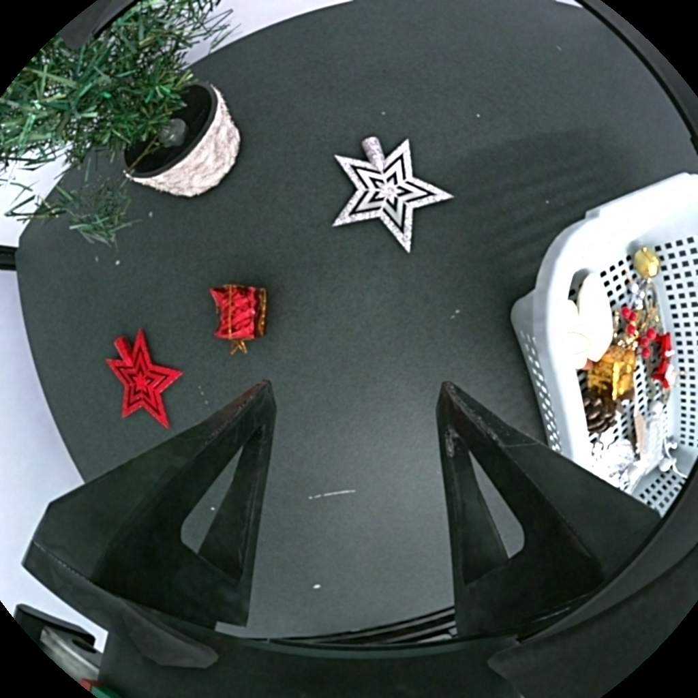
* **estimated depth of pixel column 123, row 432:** 24 cm
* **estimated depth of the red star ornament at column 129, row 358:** 22 cm
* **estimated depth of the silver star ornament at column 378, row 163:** 19 cm
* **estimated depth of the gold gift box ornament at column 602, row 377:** 18 cm
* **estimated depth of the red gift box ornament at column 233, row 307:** 18 cm
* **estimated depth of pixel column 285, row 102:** 20 cm
